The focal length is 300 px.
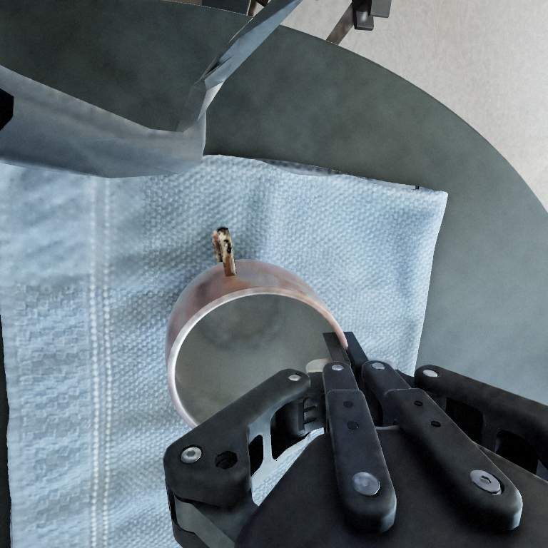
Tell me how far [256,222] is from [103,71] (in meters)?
0.14

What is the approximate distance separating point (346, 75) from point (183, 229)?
17.5cm

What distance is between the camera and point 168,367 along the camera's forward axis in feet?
0.44

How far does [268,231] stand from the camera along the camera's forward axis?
0.23 m

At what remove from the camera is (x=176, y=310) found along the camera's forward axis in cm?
15.5

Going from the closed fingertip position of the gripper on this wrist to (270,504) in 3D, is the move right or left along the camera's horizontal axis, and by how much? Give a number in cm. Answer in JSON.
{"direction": "left", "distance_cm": 3.6}

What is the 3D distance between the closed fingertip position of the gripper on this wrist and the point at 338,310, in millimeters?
101

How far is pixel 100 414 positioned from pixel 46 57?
24.7 centimetres

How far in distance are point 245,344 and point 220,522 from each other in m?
0.17

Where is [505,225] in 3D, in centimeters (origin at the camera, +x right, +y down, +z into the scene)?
(23.2, -4.8, 30.3)

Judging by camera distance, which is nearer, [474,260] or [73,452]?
[73,452]

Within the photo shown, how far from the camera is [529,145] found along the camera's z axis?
3.917 ft

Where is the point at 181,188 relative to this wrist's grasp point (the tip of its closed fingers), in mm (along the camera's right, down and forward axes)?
(-100, -102, 46)

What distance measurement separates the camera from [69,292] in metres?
0.21

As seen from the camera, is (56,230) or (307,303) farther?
(56,230)

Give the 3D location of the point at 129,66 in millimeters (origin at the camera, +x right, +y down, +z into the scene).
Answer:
(-96, -138, 200)

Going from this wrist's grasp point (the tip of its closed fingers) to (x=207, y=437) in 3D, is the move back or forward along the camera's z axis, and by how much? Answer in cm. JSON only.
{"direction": "back", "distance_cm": 8.2}

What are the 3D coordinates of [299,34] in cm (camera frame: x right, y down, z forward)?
(1.9, -17.6, 22.2)

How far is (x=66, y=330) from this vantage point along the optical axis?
213mm

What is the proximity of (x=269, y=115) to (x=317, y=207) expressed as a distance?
0.08 metres

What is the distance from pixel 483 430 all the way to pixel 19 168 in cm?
27.1

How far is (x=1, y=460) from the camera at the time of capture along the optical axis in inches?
8.96

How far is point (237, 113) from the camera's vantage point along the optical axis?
0.22 metres

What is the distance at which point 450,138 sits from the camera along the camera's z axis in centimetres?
26.9

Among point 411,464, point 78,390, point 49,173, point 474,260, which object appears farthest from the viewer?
point 474,260

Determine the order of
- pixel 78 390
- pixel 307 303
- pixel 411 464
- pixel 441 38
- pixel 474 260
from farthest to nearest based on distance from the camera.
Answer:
pixel 441 38
pixel 474 260
pixel 78 390
pixel 307 303
pixel 411 464
